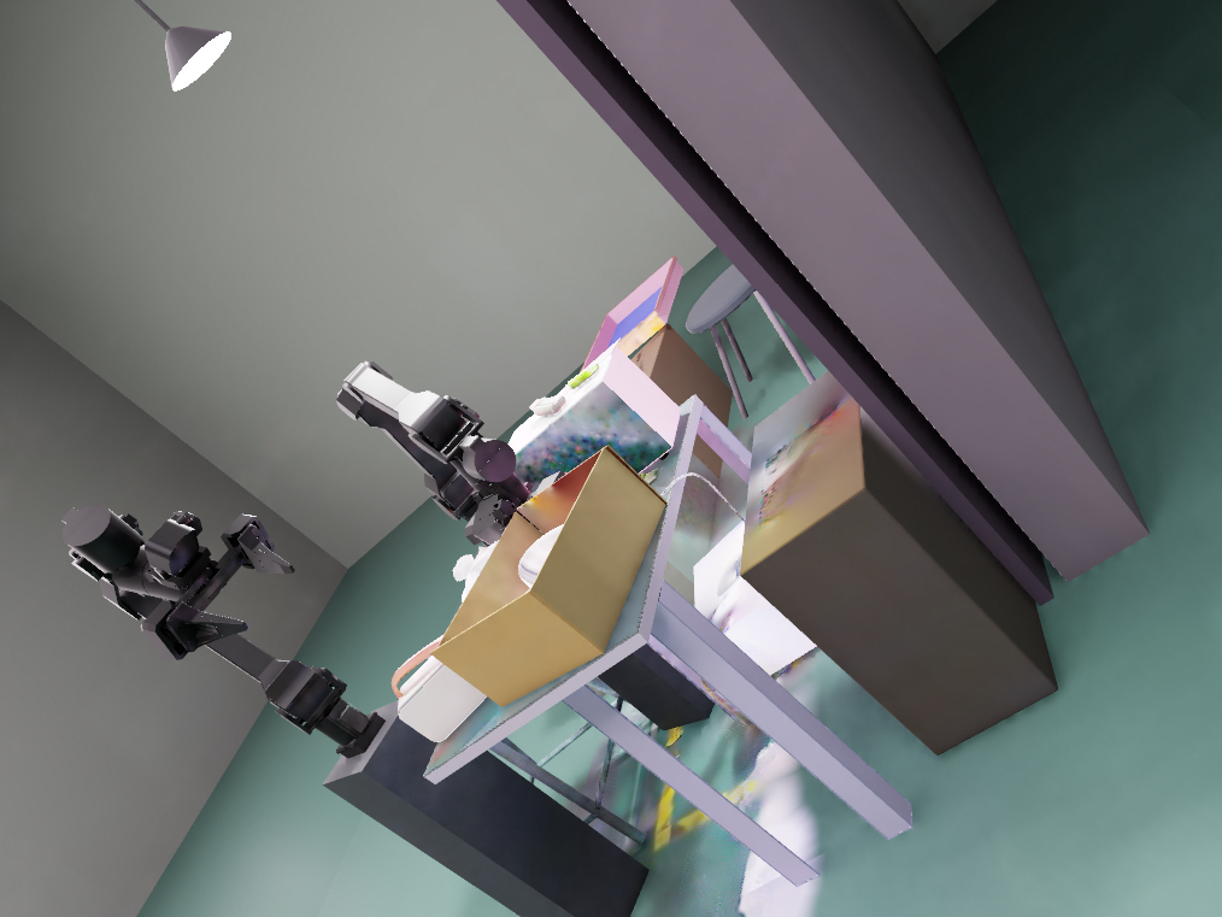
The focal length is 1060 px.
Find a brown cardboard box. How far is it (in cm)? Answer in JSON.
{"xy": [494, 640], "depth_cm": 122.8}
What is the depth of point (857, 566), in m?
1.330
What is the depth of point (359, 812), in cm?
311.2
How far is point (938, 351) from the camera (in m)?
1.376
